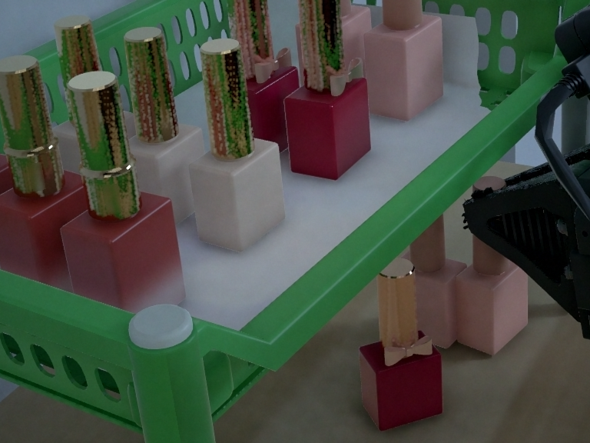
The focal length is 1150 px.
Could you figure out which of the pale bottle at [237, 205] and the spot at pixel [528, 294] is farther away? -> spot at pixel [528, 294]
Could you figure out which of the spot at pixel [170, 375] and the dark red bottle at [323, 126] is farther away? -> dark red bottle at [323, 126]
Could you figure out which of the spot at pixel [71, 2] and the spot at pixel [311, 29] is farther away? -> spot at pixel [71, 2]
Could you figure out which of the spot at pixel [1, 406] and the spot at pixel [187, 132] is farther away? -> spot at pixel [1, 406]
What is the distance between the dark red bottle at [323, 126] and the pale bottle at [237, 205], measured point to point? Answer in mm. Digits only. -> 61
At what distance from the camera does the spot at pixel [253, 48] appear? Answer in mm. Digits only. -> 462
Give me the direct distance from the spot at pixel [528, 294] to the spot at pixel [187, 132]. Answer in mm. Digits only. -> 237
